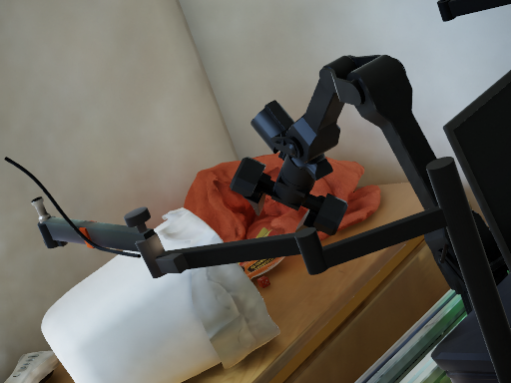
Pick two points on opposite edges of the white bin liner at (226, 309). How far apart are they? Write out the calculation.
True size ≈ 10.1 cm
Opposite edges: (202, 323), (259, 293)
Size in pixels = sqrt((259 - 202)^2 + (323 - 293)^2) = 64 px
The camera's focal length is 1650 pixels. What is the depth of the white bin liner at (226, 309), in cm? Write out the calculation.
Distance from the camera = focal length * true size / size in pixels = 1650 * 10.1 / 64 = 260.4 cm
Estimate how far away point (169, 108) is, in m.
3.15
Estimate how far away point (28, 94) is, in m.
2.85
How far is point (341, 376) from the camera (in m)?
2.61
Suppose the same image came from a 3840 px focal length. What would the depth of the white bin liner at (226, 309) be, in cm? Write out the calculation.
Distance from the camera = focal length * true size / size in pixels = 3840 * 10.1 / 64 = 606.0 cm
